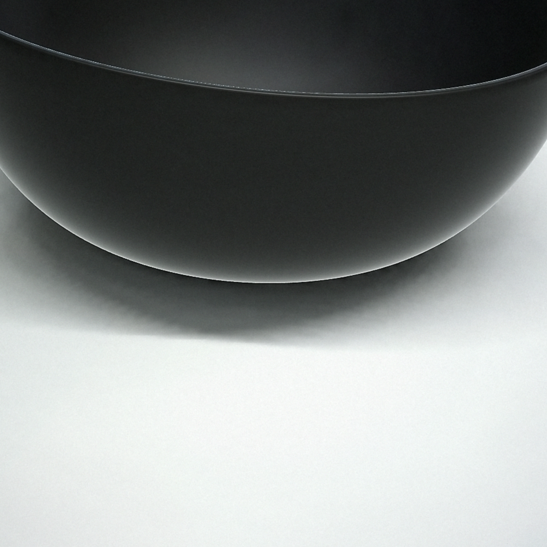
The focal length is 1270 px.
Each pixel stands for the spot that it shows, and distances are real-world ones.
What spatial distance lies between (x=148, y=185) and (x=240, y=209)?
0.066 ft

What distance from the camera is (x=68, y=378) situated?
0.279 metres

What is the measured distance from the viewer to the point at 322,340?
0.299m

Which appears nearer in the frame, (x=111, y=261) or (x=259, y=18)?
(x=111, y=261)

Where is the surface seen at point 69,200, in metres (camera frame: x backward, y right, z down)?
(-0.288, -0.046, -0.017)

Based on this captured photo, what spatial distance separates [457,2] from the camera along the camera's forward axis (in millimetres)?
382

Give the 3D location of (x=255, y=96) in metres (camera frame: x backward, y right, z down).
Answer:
(-0.251, -0.004, -0.035)

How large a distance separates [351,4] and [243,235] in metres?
0.148

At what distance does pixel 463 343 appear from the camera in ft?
0.987

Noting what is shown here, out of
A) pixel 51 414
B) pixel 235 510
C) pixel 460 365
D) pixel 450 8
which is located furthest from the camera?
pixel 450 8

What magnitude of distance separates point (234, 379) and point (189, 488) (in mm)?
39

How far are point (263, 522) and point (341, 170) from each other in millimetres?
74

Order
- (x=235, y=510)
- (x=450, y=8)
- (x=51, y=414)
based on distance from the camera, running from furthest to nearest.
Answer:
(x=450, y=8)
(x=51, y=414)
(x=235, y=510)

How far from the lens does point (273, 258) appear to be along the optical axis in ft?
0.939

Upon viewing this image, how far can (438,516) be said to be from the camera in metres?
0.246

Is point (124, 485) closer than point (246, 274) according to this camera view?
Yes

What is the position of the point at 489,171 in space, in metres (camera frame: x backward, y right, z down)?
(-0.287, 0.049, -0.023)

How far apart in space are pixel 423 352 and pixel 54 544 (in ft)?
0.339

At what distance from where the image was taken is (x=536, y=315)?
31.4cm

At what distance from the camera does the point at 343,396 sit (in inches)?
11.00

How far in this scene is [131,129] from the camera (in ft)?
0.855

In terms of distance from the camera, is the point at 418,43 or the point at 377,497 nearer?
the point at 377,497

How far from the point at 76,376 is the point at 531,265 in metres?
0.128
